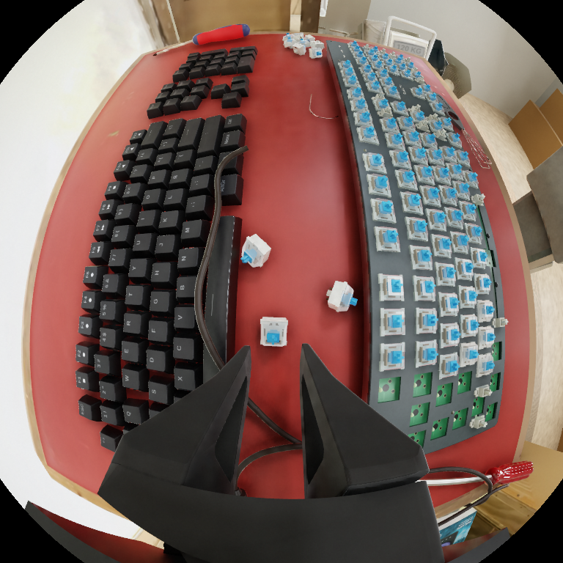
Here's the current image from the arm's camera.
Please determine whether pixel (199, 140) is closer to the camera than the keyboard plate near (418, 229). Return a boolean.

false

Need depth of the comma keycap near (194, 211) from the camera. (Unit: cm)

I'd say 14.4 centimeters.

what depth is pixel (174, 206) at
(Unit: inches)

Depth: 5.8 inches.

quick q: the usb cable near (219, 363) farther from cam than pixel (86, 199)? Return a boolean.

false

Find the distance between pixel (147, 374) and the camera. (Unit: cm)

It's roughly 12.9 centimeters from the lens.

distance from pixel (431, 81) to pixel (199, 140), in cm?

They're about 34.7 centimeters apart.

